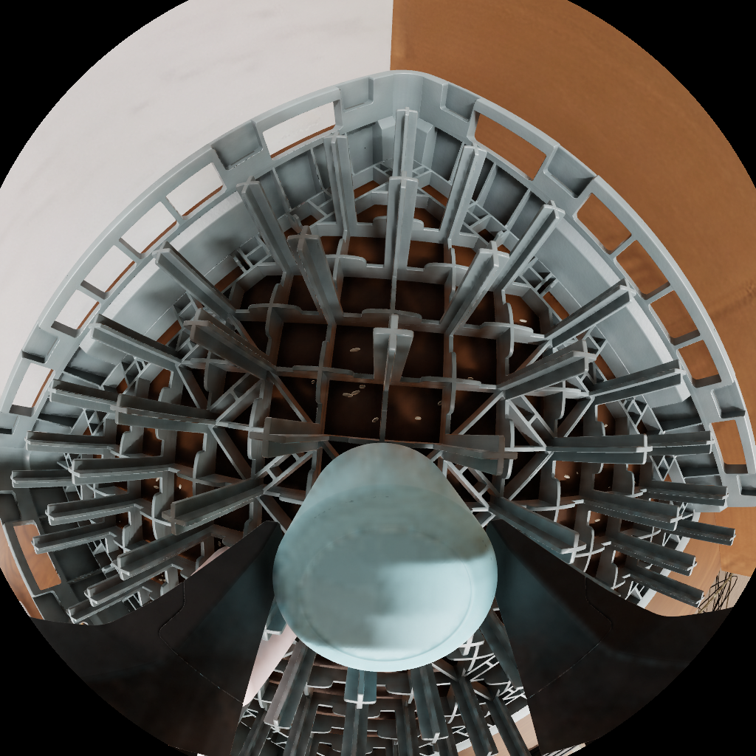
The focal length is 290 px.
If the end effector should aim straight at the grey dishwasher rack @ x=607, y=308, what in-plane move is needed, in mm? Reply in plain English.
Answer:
Aligning the claw with the grey dishwasher rack @ x=607, y=308 in the tool frame takes 118 mm right and 71 mm up.
